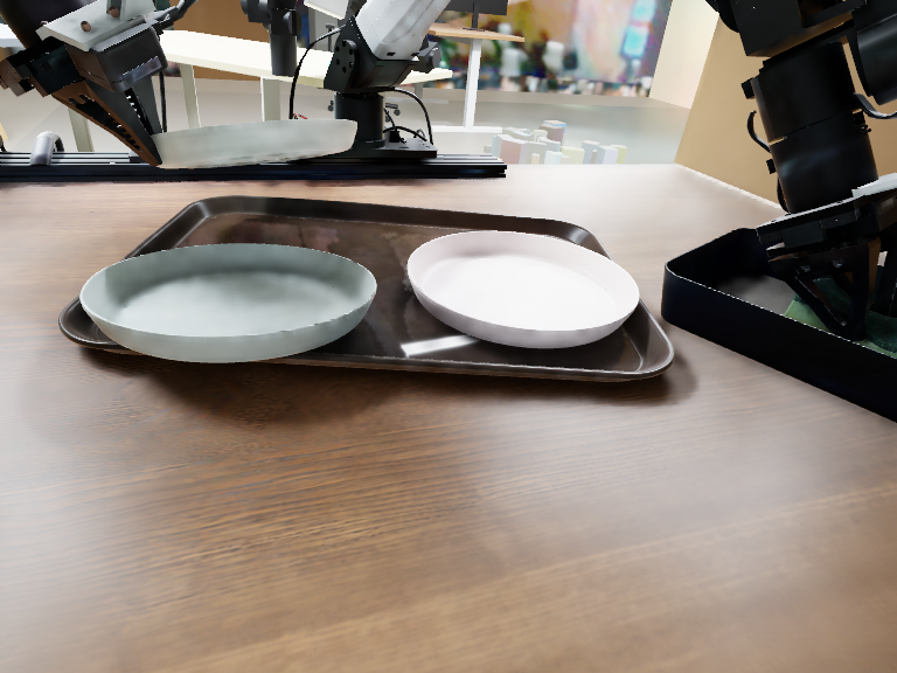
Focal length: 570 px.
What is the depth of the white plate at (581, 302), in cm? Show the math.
True span ≈ 18.3 cm
Edges: (408, 275), (637, 304)
Span in pixels = √((637 - 408)² + (304 - 275)²) = 231 px
Depth = focal length × true span / span in pixels = 570 × 18.3 / 231 = 45.2 cm
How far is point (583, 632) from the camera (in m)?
0.223
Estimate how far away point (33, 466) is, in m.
0.272
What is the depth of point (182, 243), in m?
0.504
